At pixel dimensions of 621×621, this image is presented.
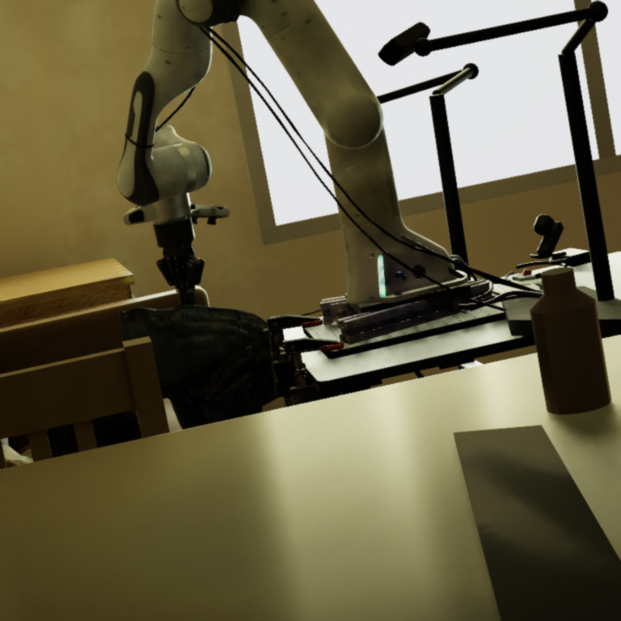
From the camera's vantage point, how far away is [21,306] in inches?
198.45

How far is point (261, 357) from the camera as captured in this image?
4.06 m

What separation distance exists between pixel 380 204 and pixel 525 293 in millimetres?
304

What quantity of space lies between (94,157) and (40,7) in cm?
41.4

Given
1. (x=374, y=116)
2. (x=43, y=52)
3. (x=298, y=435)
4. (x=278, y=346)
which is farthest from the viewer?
(x=43, y=52)

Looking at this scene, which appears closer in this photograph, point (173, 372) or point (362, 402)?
point (362, 402)

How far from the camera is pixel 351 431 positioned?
6.857ft

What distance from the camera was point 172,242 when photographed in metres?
4.00

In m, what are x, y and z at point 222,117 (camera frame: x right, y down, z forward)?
(-0.234, -0.514, 5.511)

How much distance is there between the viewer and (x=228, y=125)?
551.6 centimetres

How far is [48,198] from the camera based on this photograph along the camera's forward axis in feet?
17.96

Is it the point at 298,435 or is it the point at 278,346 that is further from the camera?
the point at 278,346

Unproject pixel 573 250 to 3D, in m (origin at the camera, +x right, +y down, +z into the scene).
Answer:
(0.519, -0.119, 4.076)

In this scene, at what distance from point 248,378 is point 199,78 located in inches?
24.88

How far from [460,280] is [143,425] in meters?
1.41

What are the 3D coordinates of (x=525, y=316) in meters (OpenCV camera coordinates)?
(0.365, 0.010, 3.516)

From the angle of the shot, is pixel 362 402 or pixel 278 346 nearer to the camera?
pixel 362 402

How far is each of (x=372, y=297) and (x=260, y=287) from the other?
6.245ft

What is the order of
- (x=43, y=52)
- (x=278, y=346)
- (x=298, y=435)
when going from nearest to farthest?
(x=298, y=435) < (x=278, y=346) < (x=43, y=52)

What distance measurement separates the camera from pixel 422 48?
10.198 ft

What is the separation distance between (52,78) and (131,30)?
24.2 centimetres

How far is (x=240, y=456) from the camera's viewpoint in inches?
81.64

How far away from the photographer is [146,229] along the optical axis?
18.133 feet
